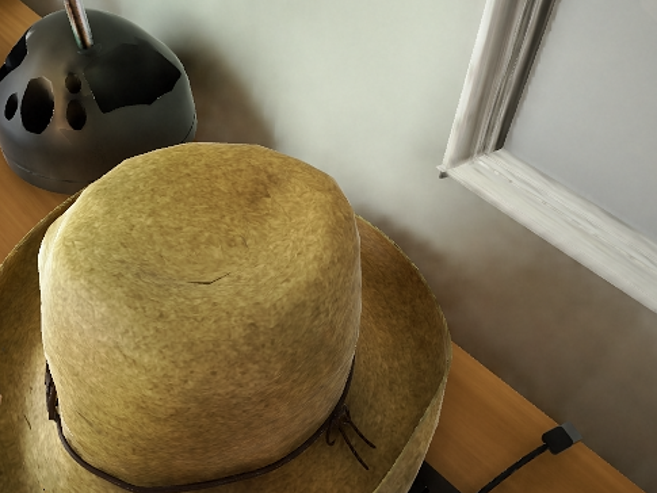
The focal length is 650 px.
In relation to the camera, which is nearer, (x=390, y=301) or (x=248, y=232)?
(x=248, y=232)

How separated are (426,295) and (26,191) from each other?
320 millimetres

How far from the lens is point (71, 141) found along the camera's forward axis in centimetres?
46.7

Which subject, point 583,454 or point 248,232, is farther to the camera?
point 583,454

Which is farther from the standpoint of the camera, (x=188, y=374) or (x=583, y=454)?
(x=583, y=454)

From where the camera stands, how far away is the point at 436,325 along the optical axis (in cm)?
39.2

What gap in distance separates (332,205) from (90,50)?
0.261 m

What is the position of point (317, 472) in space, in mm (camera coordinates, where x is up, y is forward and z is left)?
(-114, 329, 6)

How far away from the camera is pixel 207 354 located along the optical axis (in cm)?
25.5

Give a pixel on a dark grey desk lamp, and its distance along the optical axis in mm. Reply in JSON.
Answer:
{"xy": [119, 96], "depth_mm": 504}

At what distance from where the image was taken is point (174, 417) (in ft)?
0.869

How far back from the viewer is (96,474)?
0.998ft

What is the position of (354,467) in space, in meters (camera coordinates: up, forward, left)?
(-0.115, 0.337, -0.013)

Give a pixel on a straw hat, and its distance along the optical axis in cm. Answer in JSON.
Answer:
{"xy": [175, 321], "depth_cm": 25.8}

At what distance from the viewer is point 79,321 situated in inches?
10.50

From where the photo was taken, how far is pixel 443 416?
0.392 m

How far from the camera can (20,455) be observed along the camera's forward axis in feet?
1.152

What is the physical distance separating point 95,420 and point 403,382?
175 millimetres

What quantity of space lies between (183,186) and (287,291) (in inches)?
3.73
